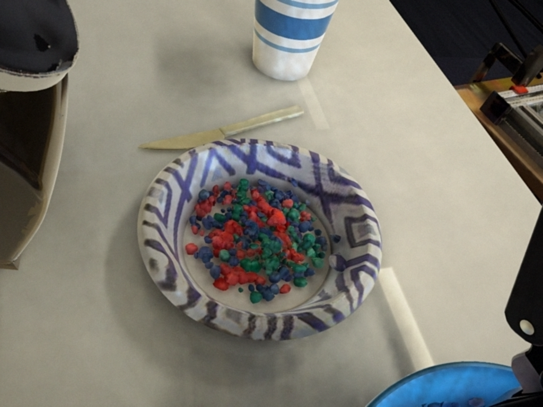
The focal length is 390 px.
Depth comparison of point (143, 168) and point (160, 308): the farther is point (143, 168).
Checking the knife seen at (202, 140) against point (355, 267), the one with less depth is point (355, 267).
Comparing point (322, 109) with point (298, 332), the nearer to the camera is point (298, 332).
From the lens, point (193, 354) is about 0.21 metres away.
The z-distance from the camera to point (435, 352) is 0.24 metres.
The Euclidean distance from point (355, 267) to point (322, 109) measures 0.18 metres.
